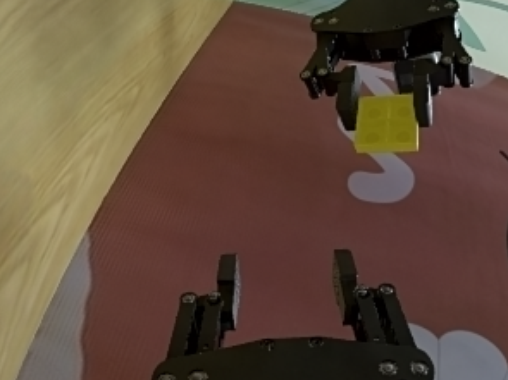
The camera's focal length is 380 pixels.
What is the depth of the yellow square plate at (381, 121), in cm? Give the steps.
Actual size ≈ 3.2 cm
Edge pixels: (356, 122), (418, 122)
Size in the image = 418 − 356 = 62 px
Depth = focal length × actual size / size in the image = 380 × 3.2 / 62 = 19.6 cm
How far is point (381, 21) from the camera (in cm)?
19.9
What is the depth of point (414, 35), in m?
0.214
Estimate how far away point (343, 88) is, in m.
0.189
